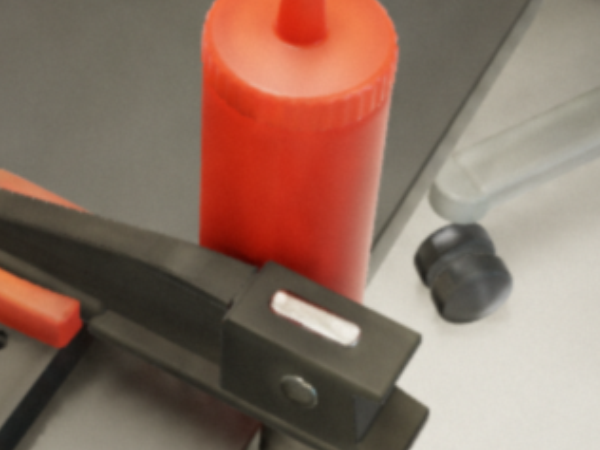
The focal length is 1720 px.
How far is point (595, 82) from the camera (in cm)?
145.3
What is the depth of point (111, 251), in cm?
32.8
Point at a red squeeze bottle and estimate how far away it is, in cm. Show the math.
Position in the image: (304, 54)
Opposite edges: (201, 99), (387, 125)
Size in the image = √((387 - 201)² + (125 - 99)²) = 188 px
True size ≈ 3.4 cm
Distance from the camera = focal length × true size / size in the image = 1720 × 3.4 / 188 = 31.1 cm
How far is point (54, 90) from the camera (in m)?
0.411
